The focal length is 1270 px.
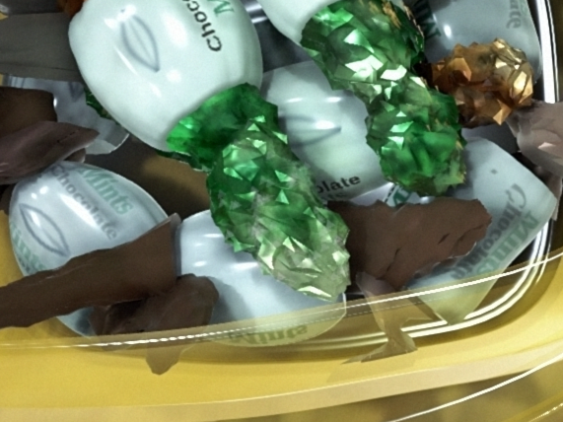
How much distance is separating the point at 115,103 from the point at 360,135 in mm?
30

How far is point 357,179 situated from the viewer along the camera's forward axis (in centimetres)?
15.7

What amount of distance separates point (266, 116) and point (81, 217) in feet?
0.094

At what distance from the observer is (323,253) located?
148 mm

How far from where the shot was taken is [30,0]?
0.169m

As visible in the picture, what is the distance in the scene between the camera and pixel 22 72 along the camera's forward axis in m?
0.155

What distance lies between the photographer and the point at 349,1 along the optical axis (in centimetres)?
14.6

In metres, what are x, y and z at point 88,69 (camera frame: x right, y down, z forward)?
(-0.023, -0.017, 0.156)

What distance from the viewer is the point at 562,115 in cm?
14.8

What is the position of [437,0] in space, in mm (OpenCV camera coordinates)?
(20, -27, 159)

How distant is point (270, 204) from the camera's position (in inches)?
5.85

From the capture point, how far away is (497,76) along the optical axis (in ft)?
0.500

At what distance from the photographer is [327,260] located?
0.148 meters

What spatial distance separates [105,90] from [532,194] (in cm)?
5.3

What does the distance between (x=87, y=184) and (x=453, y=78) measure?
0.049 meters

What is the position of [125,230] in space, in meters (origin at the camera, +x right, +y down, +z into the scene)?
(-0.020, 0.002, 0.164)
